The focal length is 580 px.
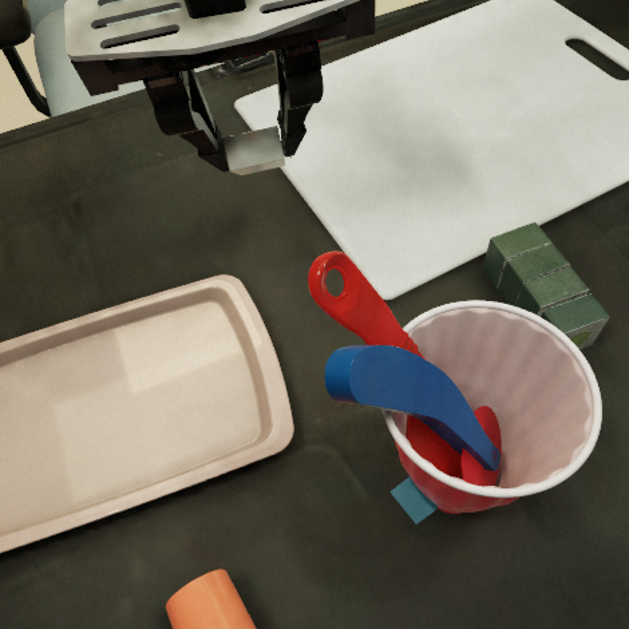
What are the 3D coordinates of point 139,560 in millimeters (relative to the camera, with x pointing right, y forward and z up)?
(-104, 341, -146)

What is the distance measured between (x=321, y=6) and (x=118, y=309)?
0.832ft

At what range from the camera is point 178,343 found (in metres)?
0.42

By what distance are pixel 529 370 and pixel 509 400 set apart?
1.29 inches

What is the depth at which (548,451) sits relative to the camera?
11.65 inches

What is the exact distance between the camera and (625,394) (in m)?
0.38

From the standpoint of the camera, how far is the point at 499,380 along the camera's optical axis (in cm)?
33.2

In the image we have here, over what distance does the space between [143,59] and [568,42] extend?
0.48m

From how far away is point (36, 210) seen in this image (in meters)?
0.51

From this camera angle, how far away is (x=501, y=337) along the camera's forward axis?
30.5cm

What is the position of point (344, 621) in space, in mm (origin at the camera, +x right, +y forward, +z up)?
(17, 317, -169)

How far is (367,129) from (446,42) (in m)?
0.15

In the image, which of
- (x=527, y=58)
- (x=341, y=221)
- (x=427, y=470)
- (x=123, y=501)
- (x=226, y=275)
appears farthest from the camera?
(x=527, y=58)

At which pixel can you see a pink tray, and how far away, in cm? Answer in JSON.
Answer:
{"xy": [162, 402], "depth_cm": 39.2}

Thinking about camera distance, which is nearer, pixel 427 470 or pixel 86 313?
pixel 427 470

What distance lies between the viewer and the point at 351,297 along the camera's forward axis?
0.822 feet

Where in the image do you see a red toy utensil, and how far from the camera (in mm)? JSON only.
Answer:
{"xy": [370, 312], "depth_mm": 259}

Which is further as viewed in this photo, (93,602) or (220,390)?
(220,390)

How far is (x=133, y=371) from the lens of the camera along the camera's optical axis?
1.335 ft
